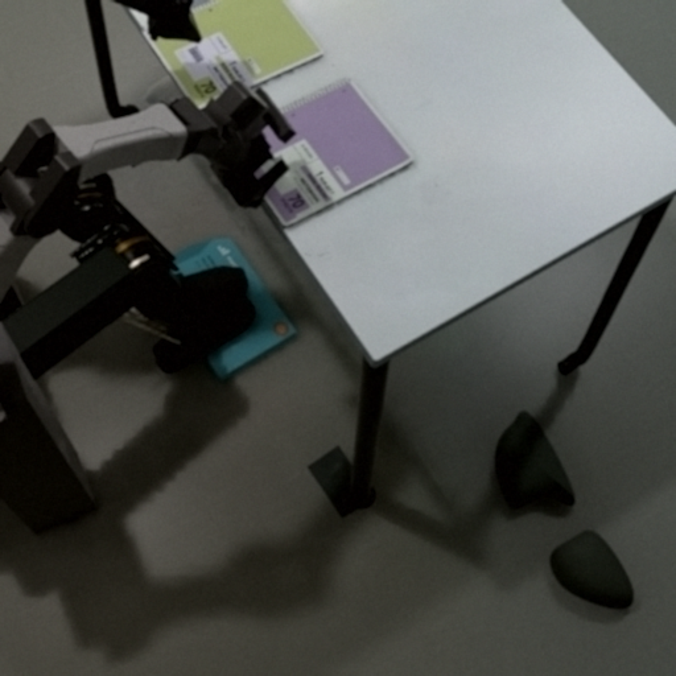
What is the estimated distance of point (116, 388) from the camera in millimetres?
2198

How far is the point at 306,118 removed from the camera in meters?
1.638

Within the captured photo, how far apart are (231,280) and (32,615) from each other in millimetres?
860

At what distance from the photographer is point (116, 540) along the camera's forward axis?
205.4 centimetres

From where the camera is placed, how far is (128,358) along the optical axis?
2231 mm

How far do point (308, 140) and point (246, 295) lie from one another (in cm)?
73.2

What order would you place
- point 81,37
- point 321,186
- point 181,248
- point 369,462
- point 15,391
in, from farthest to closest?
point 81,37, point 181,248, point 369,462, point 321,186, point 15,391

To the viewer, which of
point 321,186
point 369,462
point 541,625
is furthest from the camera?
point 541,625

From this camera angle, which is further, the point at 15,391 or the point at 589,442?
the point at 589,442

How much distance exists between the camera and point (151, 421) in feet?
7.121

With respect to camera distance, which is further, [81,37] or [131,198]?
[81,37]

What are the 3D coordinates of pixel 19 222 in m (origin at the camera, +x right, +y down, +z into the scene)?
(-0.406, -0.147, 1.204)

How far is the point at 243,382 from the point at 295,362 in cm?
13.2

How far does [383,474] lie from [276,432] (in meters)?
0.264

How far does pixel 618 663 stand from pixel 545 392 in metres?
0.625

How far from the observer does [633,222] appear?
2491 mm

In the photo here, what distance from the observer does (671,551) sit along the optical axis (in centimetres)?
213.3

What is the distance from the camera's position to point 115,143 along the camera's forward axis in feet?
4.041

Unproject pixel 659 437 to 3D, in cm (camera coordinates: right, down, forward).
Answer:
(76.3, 23.6, 224.4)

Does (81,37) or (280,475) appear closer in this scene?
(280,475)

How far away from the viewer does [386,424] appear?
2.209 metres

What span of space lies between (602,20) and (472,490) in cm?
149.7

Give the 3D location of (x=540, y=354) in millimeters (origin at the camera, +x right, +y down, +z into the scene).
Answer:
(495, 40, 2313)
